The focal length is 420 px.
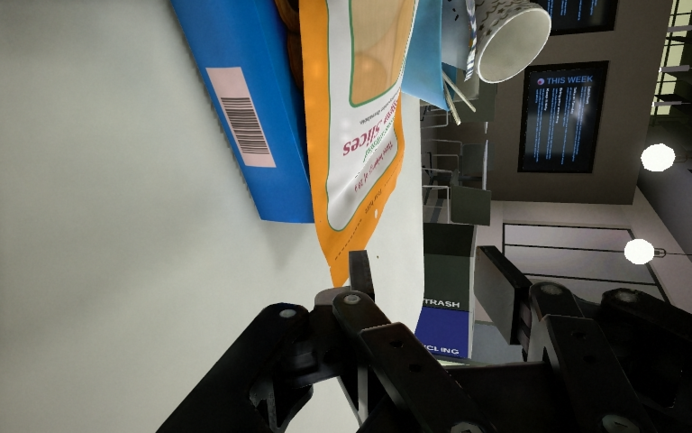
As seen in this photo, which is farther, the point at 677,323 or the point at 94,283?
the point at 94,283

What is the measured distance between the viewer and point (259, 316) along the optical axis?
4.48 inches

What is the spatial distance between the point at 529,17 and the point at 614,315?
457mm

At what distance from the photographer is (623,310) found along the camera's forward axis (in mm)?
113

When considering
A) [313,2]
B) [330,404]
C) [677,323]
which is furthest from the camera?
[330,404]

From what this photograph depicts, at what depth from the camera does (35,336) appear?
13.0cm

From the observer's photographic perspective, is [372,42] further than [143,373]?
Yes

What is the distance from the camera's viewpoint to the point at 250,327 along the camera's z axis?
10.8cm

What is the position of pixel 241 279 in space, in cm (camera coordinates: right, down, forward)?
(-5.8, 3.5, 23.4)

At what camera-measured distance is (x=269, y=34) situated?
0.566 ft

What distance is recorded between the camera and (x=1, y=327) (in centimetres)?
12.1

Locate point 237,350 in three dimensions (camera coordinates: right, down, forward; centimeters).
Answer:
(-2.6, 3.2, 10.0)

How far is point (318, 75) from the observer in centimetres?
18.8

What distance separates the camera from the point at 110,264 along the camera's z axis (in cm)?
15.4

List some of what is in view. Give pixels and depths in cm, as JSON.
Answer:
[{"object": "orange packet", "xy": [333, 48], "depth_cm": 18.8}, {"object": "white paper cup", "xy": [511, 34], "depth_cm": 50.2}]

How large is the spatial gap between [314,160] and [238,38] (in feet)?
0.22

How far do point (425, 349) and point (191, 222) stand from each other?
0.452ft

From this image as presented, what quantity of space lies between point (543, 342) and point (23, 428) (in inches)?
6.00
